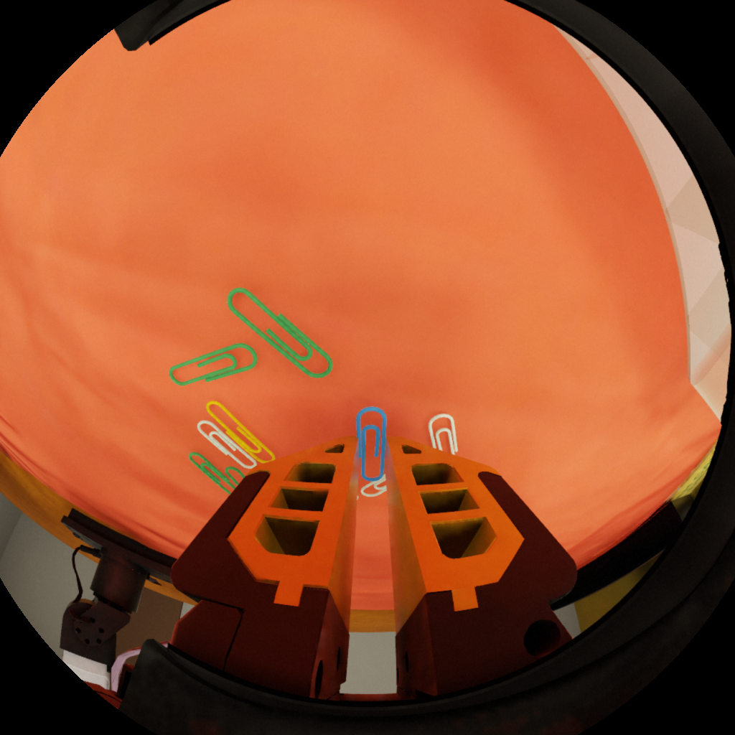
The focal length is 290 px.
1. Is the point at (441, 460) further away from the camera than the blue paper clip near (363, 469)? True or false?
False.
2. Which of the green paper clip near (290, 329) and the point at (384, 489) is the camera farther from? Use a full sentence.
In terms of distance to the camera, between the green paper clip near (290, 329) and the point at (384, 489) the larger belongs to the point at (384, 489).
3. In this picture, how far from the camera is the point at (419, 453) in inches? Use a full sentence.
Looking through the camera, the point at (419, 453) is about 3.0 inches away.
